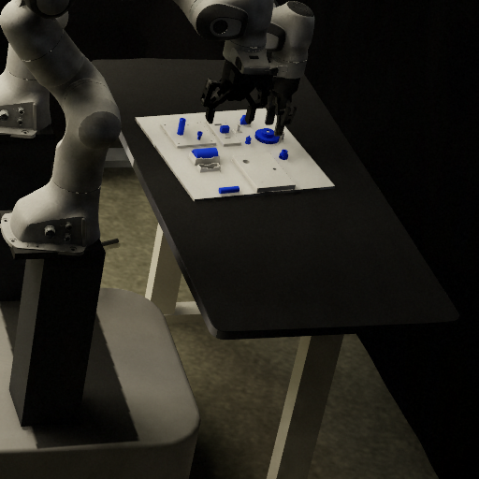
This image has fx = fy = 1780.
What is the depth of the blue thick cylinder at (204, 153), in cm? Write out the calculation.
Real size ~ 6.1 cm
Endpoints: (193, 154), (217, 152)
Apparent size = sqrt((217 - 193)**2 + (154 - 152)**2) = 24 px
Distance from the camera = focal length * real size / apparent size = 1780 * 6.1 / 24 = 452.4 cm
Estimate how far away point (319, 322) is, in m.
3.90
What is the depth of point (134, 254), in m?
5.45
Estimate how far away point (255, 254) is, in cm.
408.2
